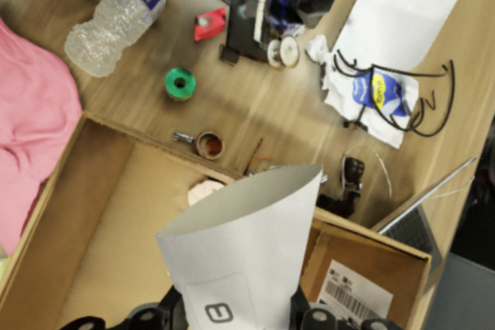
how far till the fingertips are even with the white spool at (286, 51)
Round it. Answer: 31 cm
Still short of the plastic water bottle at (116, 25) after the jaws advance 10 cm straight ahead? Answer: yep
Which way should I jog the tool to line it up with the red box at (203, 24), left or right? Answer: left
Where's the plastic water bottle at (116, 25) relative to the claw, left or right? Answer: left
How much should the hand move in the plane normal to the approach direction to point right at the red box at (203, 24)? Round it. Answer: left: 7 cm; up: 31 cm
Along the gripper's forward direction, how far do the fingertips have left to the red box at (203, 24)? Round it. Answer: 28 cm
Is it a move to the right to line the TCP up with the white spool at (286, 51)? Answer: yep
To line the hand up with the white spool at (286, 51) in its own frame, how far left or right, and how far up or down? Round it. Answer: right: 8 cm; up: 28 cm
